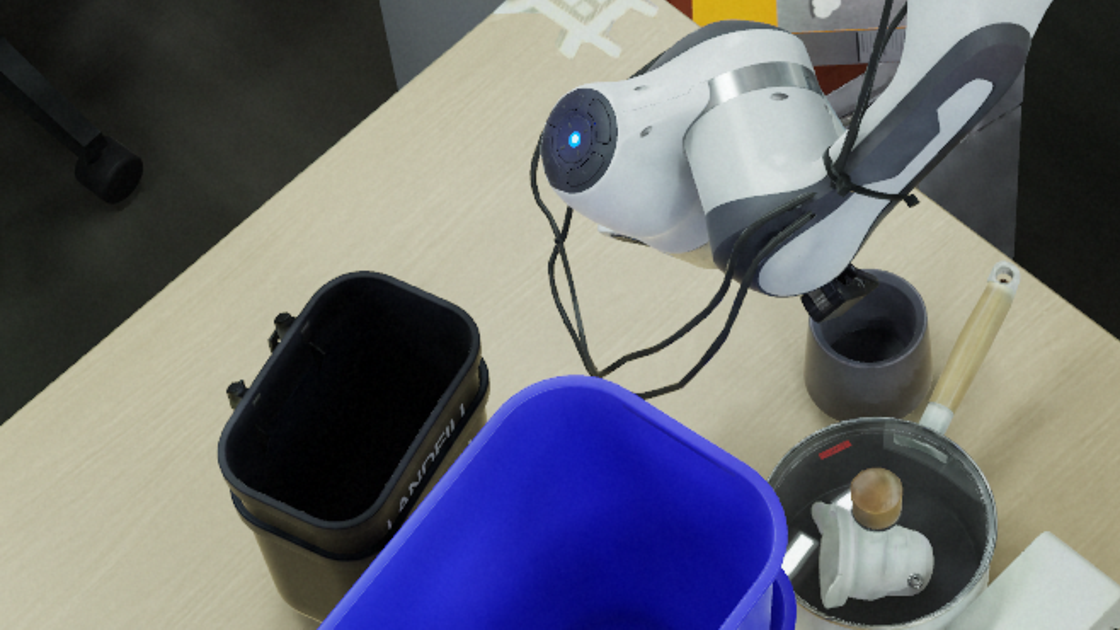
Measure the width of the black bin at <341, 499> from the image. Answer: 0.13 m.
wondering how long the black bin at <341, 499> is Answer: 0.19 m.
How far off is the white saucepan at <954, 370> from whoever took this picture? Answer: 2.47 m.
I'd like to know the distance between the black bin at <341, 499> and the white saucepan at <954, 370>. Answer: 0.45 m.
